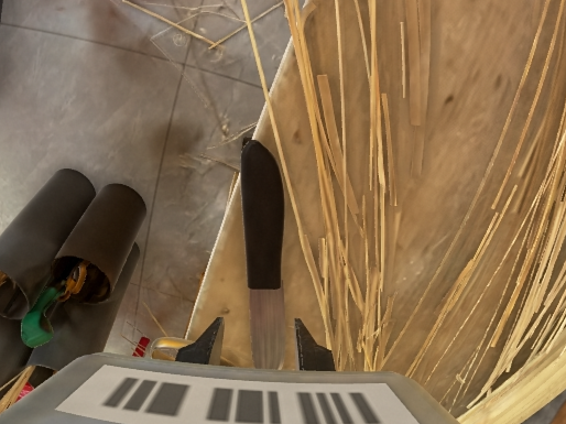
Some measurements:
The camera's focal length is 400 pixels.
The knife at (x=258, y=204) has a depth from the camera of 20.7 cm.
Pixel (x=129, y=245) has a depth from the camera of 63.3 cm.
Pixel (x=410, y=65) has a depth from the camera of 18.0 cm.
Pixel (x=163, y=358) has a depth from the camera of 29.8 cm.
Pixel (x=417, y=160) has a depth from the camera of 20.8 cm.
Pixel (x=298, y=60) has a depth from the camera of 17.9 cm.
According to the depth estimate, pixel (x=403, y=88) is 18.7 cm from the camera.
